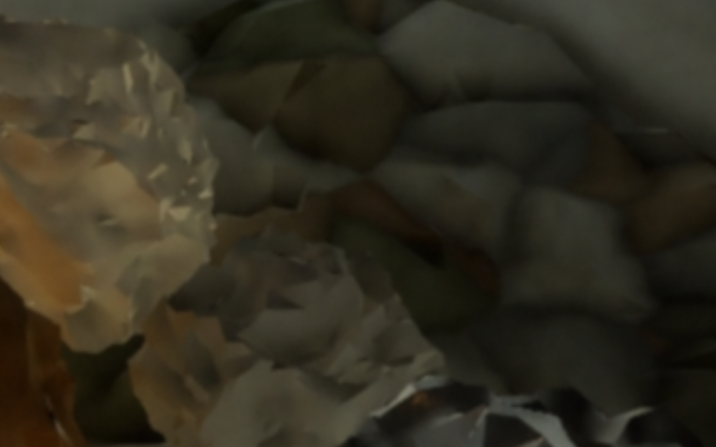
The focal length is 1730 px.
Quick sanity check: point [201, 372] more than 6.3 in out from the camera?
Yep

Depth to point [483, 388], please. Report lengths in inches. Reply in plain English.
Close to 10 in.

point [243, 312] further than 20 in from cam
Nope

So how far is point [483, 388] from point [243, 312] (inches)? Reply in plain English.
It's about 2 in.

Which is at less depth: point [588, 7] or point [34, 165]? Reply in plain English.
That would be point [34, 165].

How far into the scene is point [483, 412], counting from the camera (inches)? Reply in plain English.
9 in from the camera.

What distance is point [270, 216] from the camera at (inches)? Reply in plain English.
Roughly 14 in from the viewpoint.

